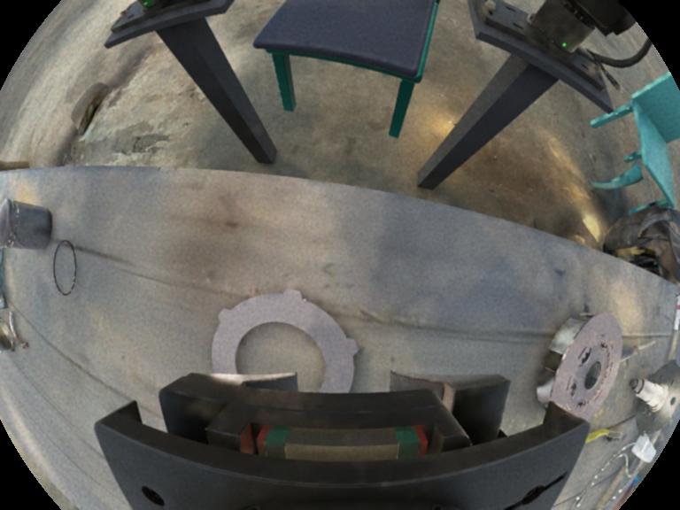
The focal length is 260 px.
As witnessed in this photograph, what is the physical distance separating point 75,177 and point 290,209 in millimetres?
266

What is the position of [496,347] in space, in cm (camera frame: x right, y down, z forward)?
(11.6, 6.9, 16.1)

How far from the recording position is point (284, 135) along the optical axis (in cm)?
77.5

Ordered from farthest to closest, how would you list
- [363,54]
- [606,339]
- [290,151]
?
[290,151]
[363,54]
[606,339]

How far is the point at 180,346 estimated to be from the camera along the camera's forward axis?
163 millimetres

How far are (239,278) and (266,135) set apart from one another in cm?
60.9

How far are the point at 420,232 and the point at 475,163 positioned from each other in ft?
2.59

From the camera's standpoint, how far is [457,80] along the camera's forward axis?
32.48 inches

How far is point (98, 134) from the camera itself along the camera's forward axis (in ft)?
2.62

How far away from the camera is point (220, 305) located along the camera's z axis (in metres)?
0.16

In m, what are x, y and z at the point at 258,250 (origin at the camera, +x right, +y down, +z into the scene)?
(-0.053, -0.003, 0.166)

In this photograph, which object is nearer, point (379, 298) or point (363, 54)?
point (379, 298)

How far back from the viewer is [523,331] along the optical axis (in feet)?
0.53

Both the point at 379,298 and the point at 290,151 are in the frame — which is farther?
the point at 290,151

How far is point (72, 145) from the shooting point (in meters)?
0.80

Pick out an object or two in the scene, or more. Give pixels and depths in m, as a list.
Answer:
- grey piston (48, 224): 0.162 m

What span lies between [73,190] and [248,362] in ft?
0.88

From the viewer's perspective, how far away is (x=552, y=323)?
161mm
